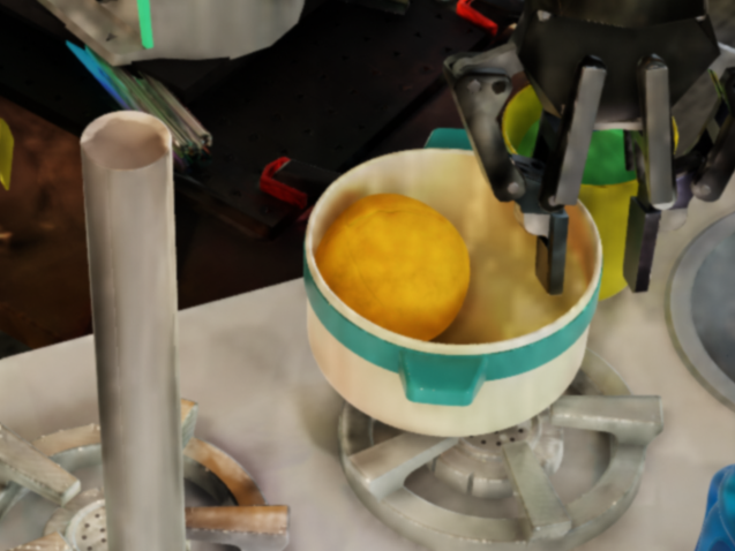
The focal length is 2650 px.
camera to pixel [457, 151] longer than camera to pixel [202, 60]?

no

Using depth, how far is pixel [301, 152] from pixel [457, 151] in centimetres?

Somewhere around 61.0cm.

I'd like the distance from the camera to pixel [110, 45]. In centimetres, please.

Roughly 175.7cm.

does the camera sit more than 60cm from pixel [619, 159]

yes

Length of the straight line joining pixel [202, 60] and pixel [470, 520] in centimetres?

About 73.3cm apart.

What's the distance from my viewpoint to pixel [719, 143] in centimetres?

Roughly 108.1cm from the viewpoint.

